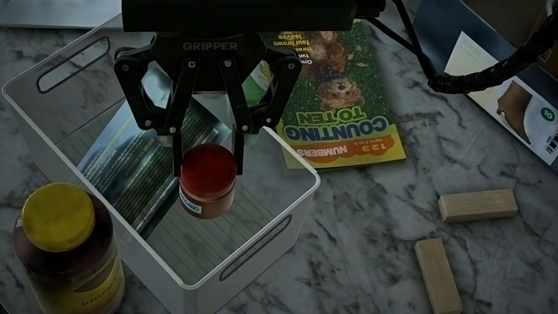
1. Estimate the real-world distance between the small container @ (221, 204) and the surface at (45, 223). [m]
0.135 m
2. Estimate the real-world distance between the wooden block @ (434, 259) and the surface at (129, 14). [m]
0.435 m
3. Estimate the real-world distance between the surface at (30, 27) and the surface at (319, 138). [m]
0.345 m
